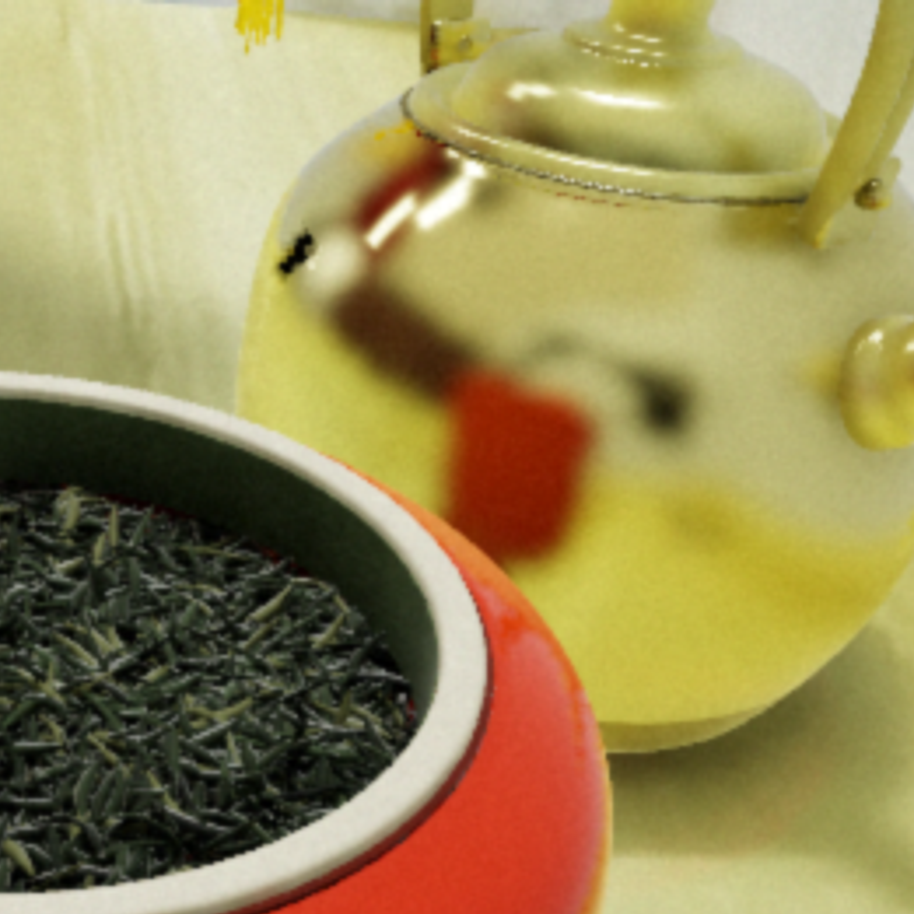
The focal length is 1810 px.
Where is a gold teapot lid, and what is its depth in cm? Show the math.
Position in the image: (625, 110)
Edges: (420, 78), (818, 106)
Span in pixels = √((818 − 420)² + (106 − 78)²) = 399 px
Real span ≈ 7.0 cm
Depth = focal length × real span / span in pixels = 1810 × 7.0 / 399 = 31.8 cm
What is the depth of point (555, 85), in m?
0.301
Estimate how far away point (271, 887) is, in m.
0.139
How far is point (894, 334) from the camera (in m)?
0.280
